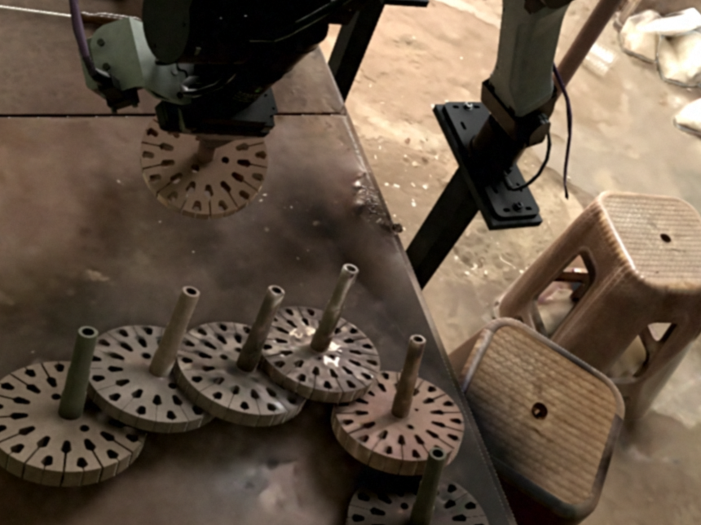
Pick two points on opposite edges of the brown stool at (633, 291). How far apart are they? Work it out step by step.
Physical size ≈ 36.9 cm
Opposite edges: (560, 234), (695, 341)
Apparent size = √((695 − 560)² + (341 − 234)²) = 172 px
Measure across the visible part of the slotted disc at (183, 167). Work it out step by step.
Physical size ≈ 12.0 cm
Opposite edges: (140, 159), (261, 184)
Apparent size = √((261 − 140)² + (184 − 159)²) = 124 px
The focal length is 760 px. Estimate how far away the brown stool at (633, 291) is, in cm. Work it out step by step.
Depth = focal length × physical size / apparent size = 760 × 36.9 / 172 = 163.0 cm
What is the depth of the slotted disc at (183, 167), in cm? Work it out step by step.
Depth = focal length × physical size / apparent size = 760 × 12.0 / 124 = 73.5 cm
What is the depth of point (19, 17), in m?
0.901
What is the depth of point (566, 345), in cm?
166.3
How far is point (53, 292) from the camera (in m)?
0.723
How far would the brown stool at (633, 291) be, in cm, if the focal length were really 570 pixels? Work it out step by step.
Depth = focal length × physical size / apparent size = 570 × 36.9 / 172 = 122.3 cm
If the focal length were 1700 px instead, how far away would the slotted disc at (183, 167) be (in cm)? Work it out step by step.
Depth = focal length × physical size / apparent size = 1700 × 12.0 / 124 = 164.5 cm
